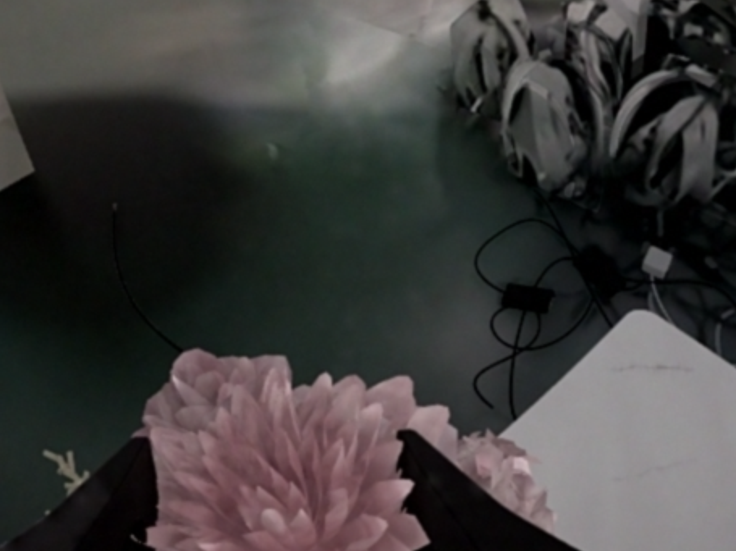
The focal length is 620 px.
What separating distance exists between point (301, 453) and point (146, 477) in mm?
27

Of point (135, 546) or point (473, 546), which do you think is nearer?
point (473, 546)

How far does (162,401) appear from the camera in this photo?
12.9 centimetres

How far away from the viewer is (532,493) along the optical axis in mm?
159

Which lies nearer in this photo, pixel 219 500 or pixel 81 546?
pixel 81 546

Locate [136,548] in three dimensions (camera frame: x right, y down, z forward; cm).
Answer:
(-3.6, 4.5, 9.0)

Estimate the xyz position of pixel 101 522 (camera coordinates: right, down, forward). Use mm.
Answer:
(-33, 32, 71)

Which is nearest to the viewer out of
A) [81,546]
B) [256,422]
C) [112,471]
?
[81,546]

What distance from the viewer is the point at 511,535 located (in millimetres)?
68

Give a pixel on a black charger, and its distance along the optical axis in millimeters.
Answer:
(518, 298), 1599 millimeters

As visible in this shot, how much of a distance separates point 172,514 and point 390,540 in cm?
4.1

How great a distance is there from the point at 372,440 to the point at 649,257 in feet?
5.83

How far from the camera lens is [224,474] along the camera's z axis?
10.2 cm

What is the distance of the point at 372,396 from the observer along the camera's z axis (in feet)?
0.41

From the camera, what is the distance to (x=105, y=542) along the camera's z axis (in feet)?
0.24

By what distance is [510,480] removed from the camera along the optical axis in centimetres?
16.2

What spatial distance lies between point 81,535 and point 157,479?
4.2cm

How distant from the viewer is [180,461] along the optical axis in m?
0.11
